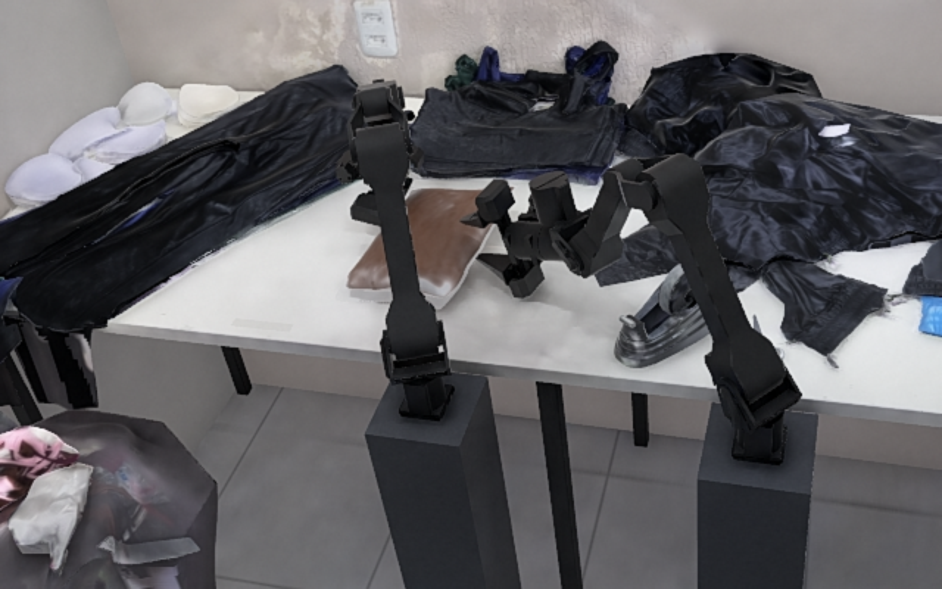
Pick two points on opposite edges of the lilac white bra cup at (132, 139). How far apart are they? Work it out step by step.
Physical span ~ 13.8 cm
Edge pixels: (95, 147), (164, 133)
Apparent span = sqrt((164 - 95)**2 + (147 - 133)**2) = 70 px
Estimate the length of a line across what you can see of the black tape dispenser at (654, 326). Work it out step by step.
Physical span ~ 8.4 cm
Edge pixels: (642, 306), (672, 356)
Apparent span = sqrt((672 - 642)**2 + (356 - 306)**2) = 58 px
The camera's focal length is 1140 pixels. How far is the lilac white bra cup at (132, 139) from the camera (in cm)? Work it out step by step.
Depth = focal length * physical span / apparent span = 1140 * 13.8 / 70 = 224.7 cm
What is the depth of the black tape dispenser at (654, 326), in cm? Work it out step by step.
Depth = focal length * physical span / apparent span = 1140 * 8.4 / 58 = 165.1 cm
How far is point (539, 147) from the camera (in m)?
2.02
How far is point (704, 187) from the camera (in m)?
1.38
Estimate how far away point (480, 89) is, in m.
2.15
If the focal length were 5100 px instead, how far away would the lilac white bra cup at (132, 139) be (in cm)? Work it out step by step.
Depth = focal length * physical span / apparent span = 5100 * 13.8 / 70 = 1005.4 cm
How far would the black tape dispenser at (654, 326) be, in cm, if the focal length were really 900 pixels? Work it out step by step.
Depth = focal length * physical span / apparent span = 900 * 8.4 / 58 = 130.3 cm
